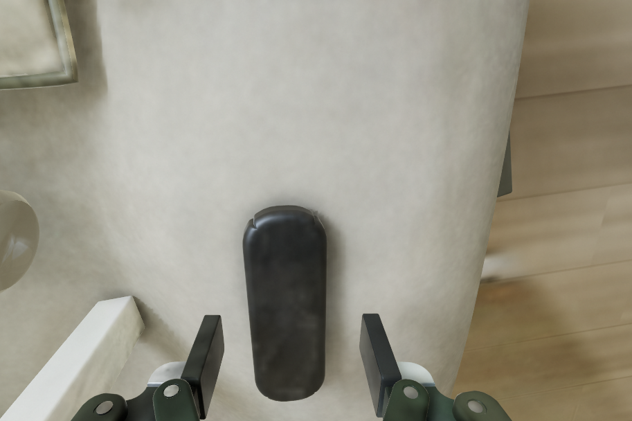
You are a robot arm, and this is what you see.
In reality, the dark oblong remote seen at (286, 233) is 38 mm wide.
